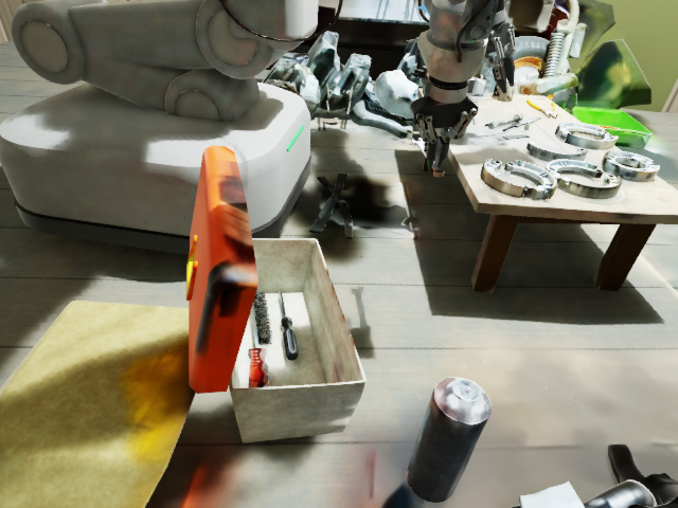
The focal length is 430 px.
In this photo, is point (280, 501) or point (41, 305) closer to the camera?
point (280, 501)

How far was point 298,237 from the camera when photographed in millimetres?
1067

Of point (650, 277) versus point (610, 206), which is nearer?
point (610, 206)

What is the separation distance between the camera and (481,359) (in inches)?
30.83

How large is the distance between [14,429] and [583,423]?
778mm

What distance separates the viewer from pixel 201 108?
907 millimetres

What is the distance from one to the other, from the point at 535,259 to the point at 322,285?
582 mm

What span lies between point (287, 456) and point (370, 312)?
12.98 inches

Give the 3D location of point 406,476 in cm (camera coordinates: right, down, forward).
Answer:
(9.4, 31.2, 60.1)

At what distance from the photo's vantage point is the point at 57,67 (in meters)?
0.91

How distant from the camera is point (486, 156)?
3.064ft

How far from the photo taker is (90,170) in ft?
2.68

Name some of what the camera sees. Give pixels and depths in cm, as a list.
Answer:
- spray can (440,458): 51.6 cm
- toolbox (237,265): 43.8 cm
- red handled wire brush (257,376): 68.8 cm

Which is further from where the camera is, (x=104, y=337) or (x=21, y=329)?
(x=21, y=329)

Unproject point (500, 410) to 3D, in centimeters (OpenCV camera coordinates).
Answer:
(26.5, 25.6, 70.1)

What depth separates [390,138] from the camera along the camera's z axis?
63.25 inches

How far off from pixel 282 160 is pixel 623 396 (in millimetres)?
779

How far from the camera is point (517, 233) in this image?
3.738 ft
